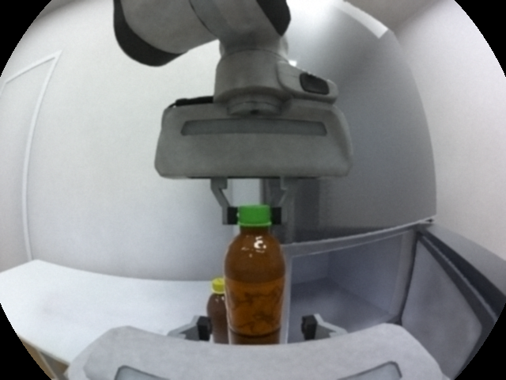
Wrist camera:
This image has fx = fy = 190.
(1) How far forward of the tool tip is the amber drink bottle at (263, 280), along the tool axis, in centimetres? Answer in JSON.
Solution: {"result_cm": 0.8}
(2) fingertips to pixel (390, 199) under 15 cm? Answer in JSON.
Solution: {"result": false}
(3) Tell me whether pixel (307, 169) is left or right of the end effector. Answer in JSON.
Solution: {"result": "right"}
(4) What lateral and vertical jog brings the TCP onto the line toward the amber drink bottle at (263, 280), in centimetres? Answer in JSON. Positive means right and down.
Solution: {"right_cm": 0.6, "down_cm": -4.0}
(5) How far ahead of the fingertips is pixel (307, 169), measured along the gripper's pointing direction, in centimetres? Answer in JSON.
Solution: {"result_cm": 2.2}
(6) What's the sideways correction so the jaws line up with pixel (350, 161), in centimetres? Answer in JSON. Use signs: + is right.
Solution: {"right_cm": 9.3}
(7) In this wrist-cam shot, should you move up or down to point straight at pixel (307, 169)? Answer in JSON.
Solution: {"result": "up"}
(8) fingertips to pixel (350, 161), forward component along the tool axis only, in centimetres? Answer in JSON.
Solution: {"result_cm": 2.0}
